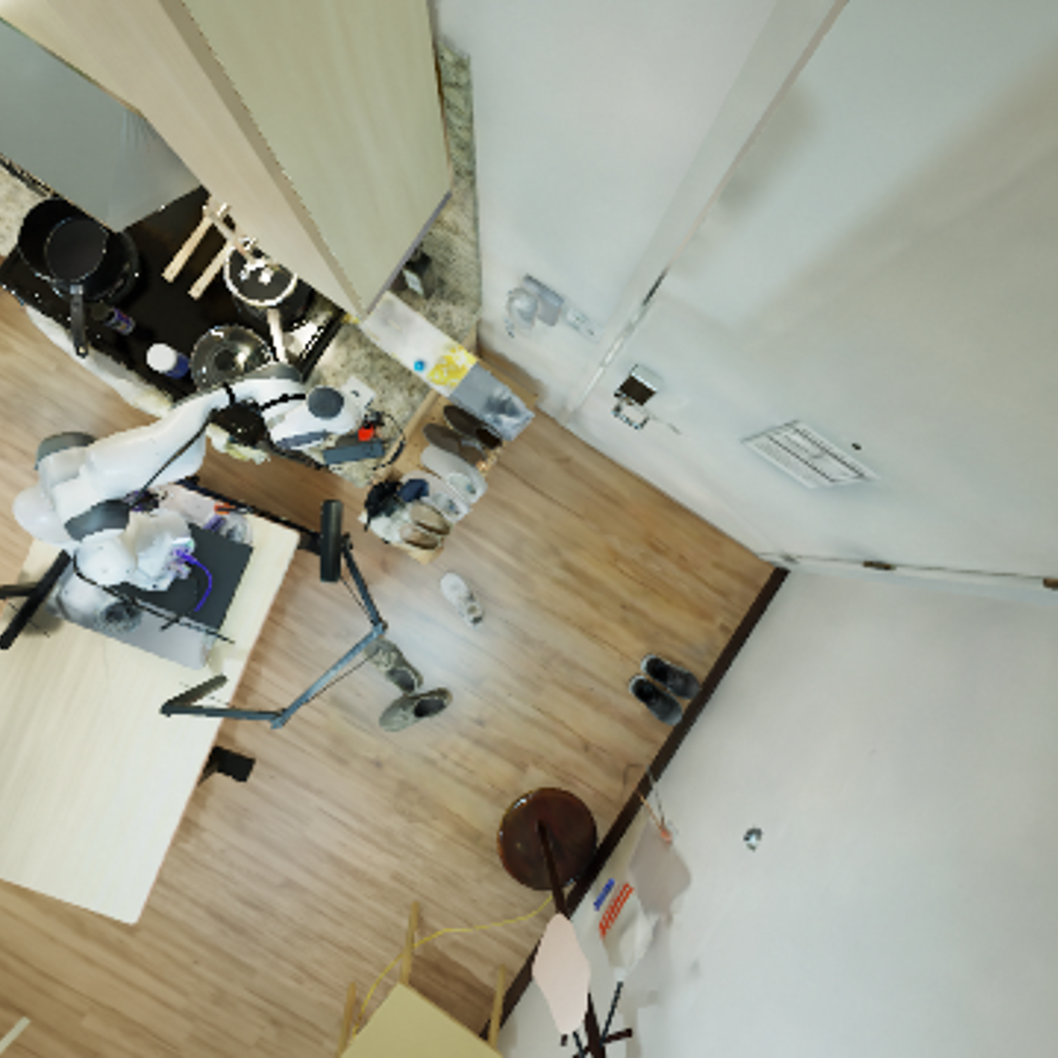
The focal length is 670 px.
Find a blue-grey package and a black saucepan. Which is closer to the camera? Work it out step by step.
Blue-grey package: pixel (506, 407), depth ≈ 210.6 cm
Black saucepan: pixel (92, 263), depth ≈ 170.8 cm
Depths: 170.8 < 210.6
Answer: black saucepan
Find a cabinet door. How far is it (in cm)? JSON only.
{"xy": [186, 66], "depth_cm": 57.9}
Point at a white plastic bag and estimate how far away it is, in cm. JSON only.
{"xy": [401, 321], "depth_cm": 178.2}
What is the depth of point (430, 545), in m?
2.22
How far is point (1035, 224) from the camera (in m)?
0.61
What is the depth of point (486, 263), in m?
1.57
